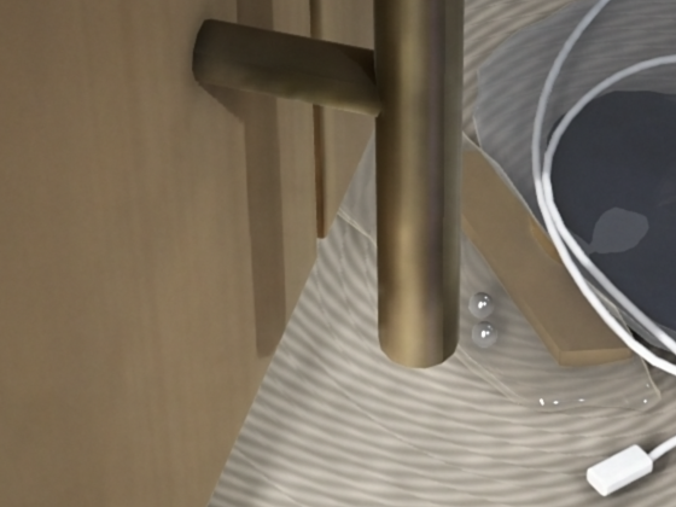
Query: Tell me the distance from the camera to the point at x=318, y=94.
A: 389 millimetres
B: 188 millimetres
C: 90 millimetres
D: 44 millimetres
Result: A
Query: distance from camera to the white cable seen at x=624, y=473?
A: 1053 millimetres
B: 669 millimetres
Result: A
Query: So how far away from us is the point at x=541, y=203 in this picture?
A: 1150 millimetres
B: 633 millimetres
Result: A
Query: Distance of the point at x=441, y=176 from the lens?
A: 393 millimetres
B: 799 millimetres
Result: A
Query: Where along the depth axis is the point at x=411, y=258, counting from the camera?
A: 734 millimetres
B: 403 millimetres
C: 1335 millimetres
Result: B
